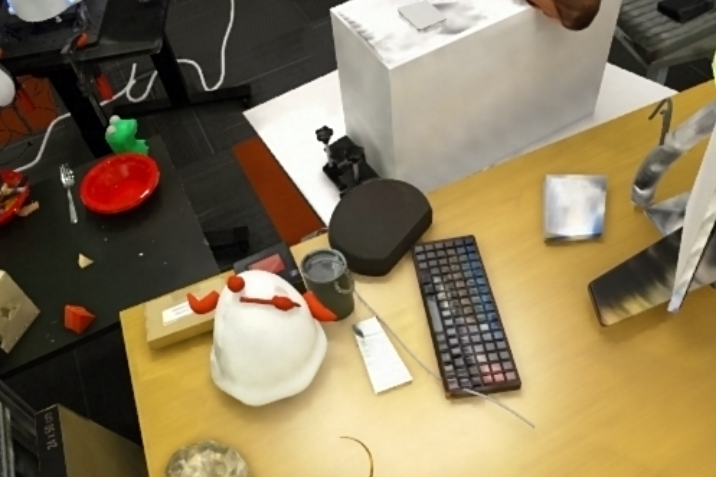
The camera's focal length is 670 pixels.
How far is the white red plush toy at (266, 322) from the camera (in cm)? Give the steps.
Physical size ~ 21.8 cm
Edges: (250, 270), (290, 396)
Size in pixels = sqrt((290 - 250)**2 + (396 - 270)**2) = 132 px
Depth = focal length * physical size / size in pixels = 670 * 21.8 / 132 = 110.7 cm
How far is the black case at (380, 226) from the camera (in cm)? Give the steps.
Physical size ~ 17.1 cm
Edges: (345, 194), (407, 251)
Size in pixels = sqrt((407 - 345)**2 + (251 - 194)**2) = 84 px
Depth = focal length * physical size / size in pixels = 670 * 17.1 / 84 = 136.4 cm
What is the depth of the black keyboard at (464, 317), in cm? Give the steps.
Physical size ~ 12.7 cm
Edges: (428, 326), (498, 309)
Size in pixels = sqrt((498 - 428)**2 + (326 - 309)**2) = 72 px
Depth = focal length * physical size / size in pixels = 670 * 12.7 / 72 = 118.2 cm
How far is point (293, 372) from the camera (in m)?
1.10
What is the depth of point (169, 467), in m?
1.08
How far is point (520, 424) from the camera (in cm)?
107.2
